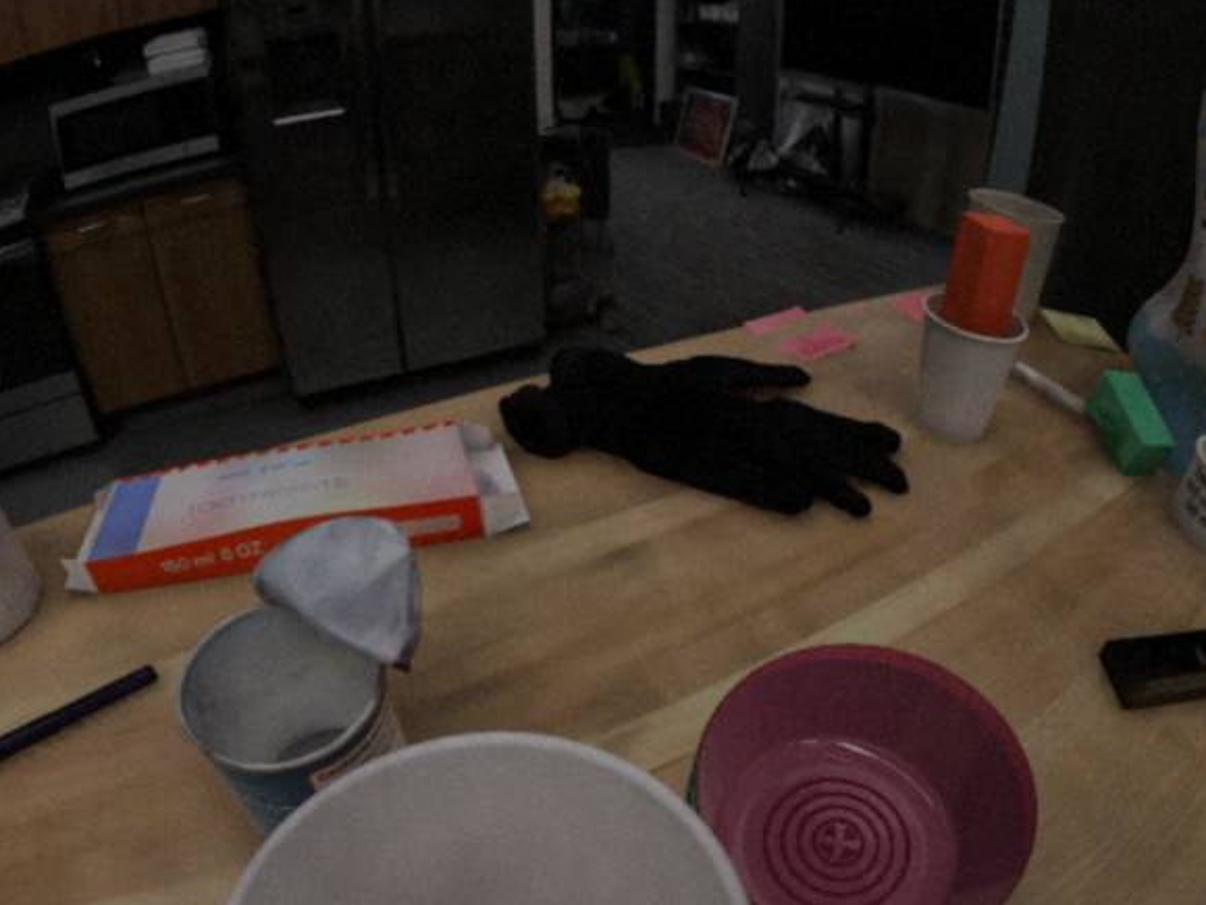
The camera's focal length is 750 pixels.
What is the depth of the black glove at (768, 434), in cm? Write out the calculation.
True span ≈ 24.3 cm
Opposite edges: (548, 383), (900, 466)
Span in the image = sqrt((900 - 548)^2 + (466 - 383)^2) = 362 px
Distance = focal length * true span / span in the image = 750 * 24.3 / 362 = 50.3 cm
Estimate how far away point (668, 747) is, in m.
0.311
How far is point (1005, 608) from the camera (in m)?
0.363
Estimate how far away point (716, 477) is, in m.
0.446
